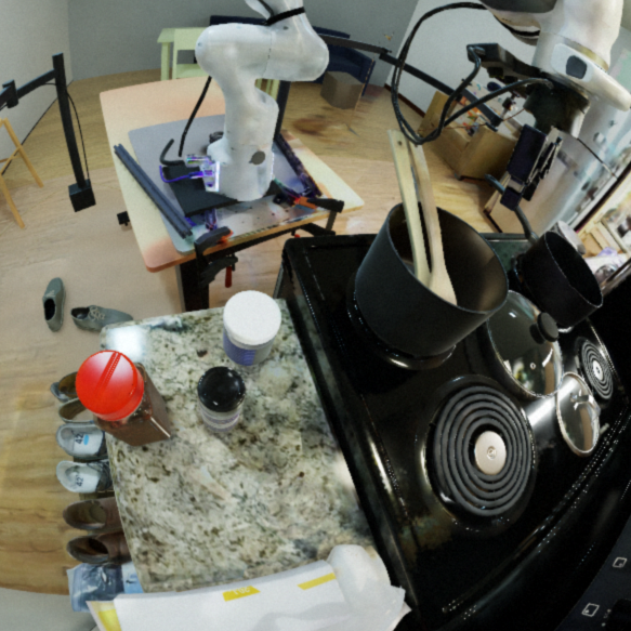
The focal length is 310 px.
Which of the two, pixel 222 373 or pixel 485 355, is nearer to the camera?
pixel 222 373

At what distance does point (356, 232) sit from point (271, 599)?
1.899 meters

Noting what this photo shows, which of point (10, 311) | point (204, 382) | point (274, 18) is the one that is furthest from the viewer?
point (10, 311)

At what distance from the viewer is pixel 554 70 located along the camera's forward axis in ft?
0.591

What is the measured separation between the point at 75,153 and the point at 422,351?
887mm

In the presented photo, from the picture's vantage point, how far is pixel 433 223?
14.80 inches

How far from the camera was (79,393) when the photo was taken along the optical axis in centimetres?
19.1

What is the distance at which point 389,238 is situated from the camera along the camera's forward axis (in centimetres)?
31.7

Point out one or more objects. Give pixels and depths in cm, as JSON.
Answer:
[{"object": "brown boot", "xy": [108, 511], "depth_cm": 42.5}, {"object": "glass lid", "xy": [517, 367], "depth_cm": 39.7}, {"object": "saucepan", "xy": [417, 318], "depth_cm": 32.4}, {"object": "black pot", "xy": [567, 275], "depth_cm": 60.2}]

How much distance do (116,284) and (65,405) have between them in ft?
2.940

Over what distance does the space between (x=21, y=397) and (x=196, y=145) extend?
126.1 centimetres

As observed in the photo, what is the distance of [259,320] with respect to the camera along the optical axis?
13.50 inches

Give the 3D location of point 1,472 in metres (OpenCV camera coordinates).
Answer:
(-1.273, 0.664, 0.696)

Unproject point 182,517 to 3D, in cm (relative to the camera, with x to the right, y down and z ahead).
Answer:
(-14.6, 22.9, 27.9)

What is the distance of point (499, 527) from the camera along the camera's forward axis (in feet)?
0.971

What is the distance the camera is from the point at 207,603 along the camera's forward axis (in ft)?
0.686

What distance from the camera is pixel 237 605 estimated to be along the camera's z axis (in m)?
0.213

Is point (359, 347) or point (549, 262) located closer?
point (359, 347)
